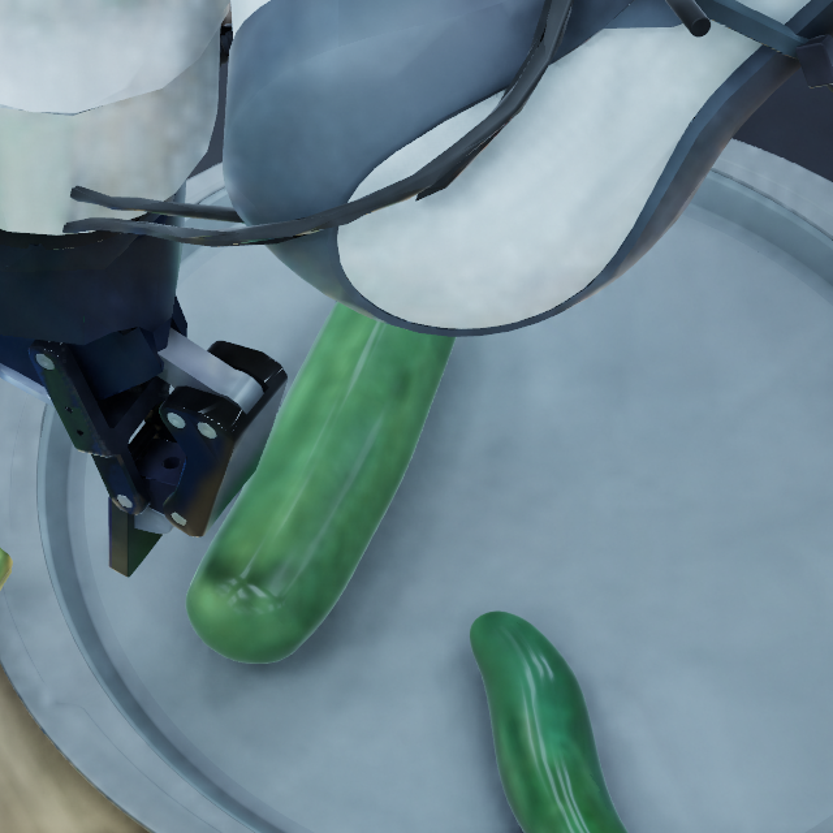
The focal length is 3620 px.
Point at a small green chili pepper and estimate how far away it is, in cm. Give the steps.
Location: (552, 764)
Opposite edges: (493, 743), (588, 712)
Span in the image = sqrt((588 - 493)^2 + (743 - 712)^2) = 100 px
True span: about 3.0 cm
Distance = focal length * true span / span in the image = 3620 * 3.0 / 100 = 108.6 cm
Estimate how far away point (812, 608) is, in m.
1.137
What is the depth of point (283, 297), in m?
1.202
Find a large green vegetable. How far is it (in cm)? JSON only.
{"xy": [336, 405], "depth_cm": 111.9}
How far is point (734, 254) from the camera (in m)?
1.225
